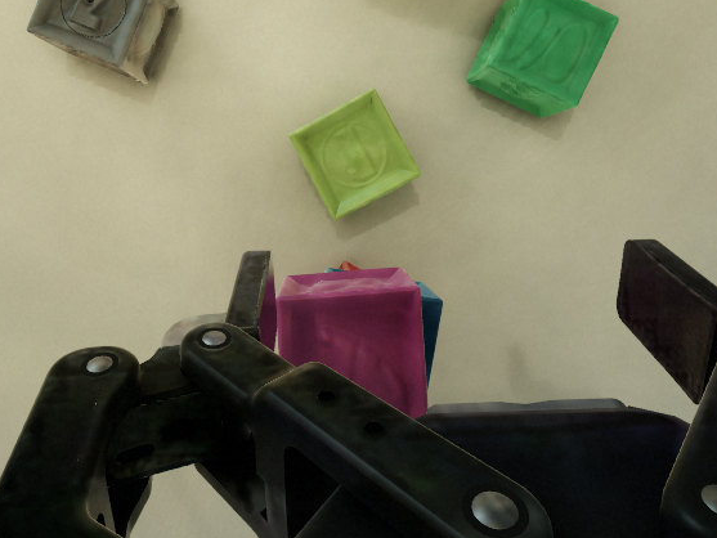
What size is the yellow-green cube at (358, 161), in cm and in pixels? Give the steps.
Physical span ≈ 5.4 cm
Edge pixels: (330, 110), (378, 198)
Apparent span = √((378 − 330)² + (198 − 110)²) = 100 px
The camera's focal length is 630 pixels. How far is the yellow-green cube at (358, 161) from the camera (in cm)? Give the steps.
Depth = focal length × physical span ÷ apparent span = 630 × 5.4 ÷ 100 = 34.0 cm
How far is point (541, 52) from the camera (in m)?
0.342
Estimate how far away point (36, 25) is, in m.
0.340
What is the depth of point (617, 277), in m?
0.396
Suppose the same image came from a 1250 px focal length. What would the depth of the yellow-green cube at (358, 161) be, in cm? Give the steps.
Depth = focal length × physical span ÷ apparent span = 1250 × 5.4 ÷ 100 = 67.5 cm
